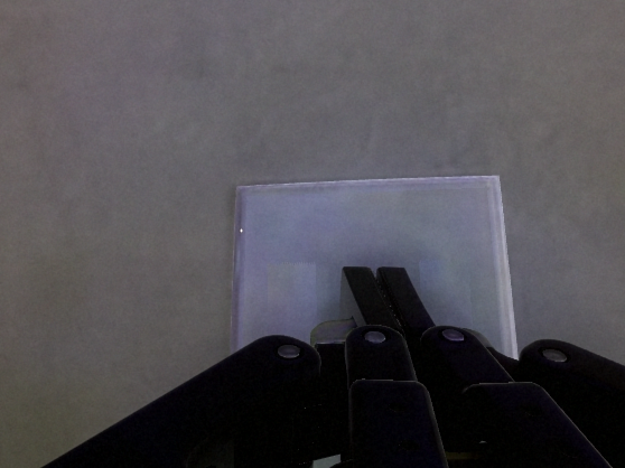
Input: Is the fingertip distance to point (434, 280) shorter than 38 millimeters? Return a boolean.
Output: True
Input: What is the fingertip distance to point (291, 261)? Tell me briefly.
Output: About 28 millimeters.
Input: How much up or down, in gripper terms, separates the jaws' aim from point (486, 179)? Tell me briefly.
Output: Moving 28 millimeters up aligns it.
Input: Is the tool tip left of point (486, 179)? Return a boolean.
Output: True
